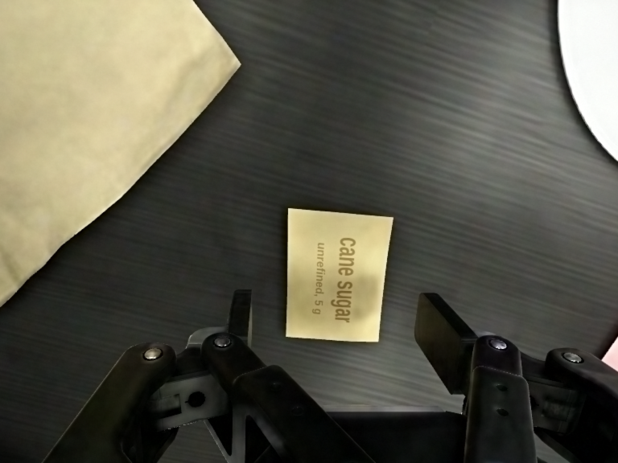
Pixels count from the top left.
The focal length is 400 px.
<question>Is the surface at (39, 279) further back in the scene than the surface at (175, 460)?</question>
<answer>No.</answer>
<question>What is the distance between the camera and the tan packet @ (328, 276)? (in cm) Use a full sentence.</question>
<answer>The tan packet @ (328, 276) appears at a camera distance of 18.1 cm.</answer>
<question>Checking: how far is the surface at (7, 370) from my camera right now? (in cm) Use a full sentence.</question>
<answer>The distance from the camera to the surface at (7, 370) is 18.5 cm.</answer>
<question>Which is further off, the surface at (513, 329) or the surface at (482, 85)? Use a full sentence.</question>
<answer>Between the surface at (482, 85) and the surface at (513, 329), the one that lies farther from the camera is the surface at (513, 329).</answer>
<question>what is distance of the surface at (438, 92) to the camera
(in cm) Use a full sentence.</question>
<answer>The estimated depth of the surface at (438, 92) from the camera is 16.9 cm.</answer>
